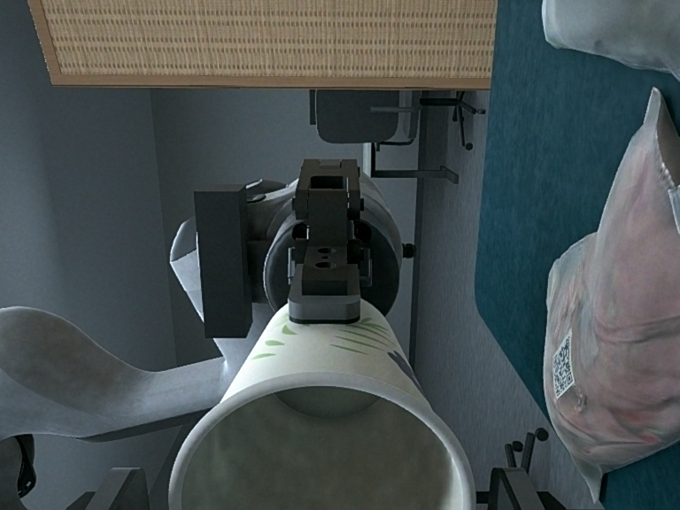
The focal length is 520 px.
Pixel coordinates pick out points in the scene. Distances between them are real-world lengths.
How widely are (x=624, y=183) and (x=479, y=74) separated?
110.1 centimetres

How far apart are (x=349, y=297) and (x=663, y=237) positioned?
0.820 ft

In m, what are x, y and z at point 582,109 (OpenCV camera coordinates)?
(0.231, -0.139, 0.492)

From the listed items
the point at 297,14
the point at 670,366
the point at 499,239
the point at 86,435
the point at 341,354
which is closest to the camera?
the point at 341,354

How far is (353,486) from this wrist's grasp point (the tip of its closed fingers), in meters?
0.041

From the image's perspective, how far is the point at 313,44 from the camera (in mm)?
1331

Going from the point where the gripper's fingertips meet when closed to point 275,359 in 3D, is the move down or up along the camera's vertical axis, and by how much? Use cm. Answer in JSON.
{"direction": "up", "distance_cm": 3.2}

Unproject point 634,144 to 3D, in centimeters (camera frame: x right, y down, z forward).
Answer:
(21.5, -8.1, 37.8)

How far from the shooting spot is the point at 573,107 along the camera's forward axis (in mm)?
510

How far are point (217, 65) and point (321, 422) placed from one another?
1.326 metres

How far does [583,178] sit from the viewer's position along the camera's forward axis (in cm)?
48.8

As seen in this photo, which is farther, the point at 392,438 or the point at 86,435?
the point at 86,435

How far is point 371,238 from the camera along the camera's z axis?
271 millimetres

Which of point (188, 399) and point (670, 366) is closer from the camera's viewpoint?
point (670, 366)

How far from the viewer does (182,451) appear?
4.63 inches

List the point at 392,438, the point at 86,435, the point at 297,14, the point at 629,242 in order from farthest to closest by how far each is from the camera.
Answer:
the point at 297,14 > the point at 86,435 > the point at 629,242 > the point at 392,438

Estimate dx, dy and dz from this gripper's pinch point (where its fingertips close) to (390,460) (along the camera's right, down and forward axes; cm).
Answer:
(2.2, 0.9, 3.6)

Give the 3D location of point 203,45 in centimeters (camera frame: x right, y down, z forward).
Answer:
(-35.3, -54.0, 133.2)

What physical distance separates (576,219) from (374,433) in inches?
15.56

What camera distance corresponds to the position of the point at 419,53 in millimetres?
1344

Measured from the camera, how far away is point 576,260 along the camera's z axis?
445mm

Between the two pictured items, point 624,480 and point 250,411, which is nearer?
point 250,411

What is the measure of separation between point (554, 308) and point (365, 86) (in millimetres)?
1052

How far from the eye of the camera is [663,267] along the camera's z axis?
31.0 centimetres

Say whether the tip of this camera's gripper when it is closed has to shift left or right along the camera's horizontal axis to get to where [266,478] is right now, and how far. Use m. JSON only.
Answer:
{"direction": "left", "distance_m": 0.018}

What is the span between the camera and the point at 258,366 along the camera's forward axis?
0.135 metres
